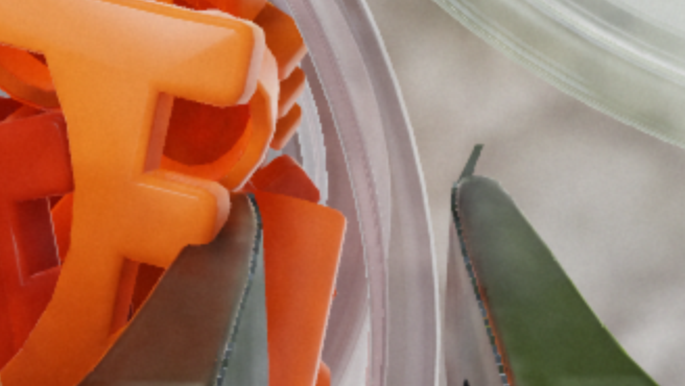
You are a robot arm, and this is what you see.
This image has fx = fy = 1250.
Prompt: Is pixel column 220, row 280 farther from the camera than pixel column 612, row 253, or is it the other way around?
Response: Pixel column 612, row 253.

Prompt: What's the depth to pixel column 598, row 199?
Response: 191 millimetres.

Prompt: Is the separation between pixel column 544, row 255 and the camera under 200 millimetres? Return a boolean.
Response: True

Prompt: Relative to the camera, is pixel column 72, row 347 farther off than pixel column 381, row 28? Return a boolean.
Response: False

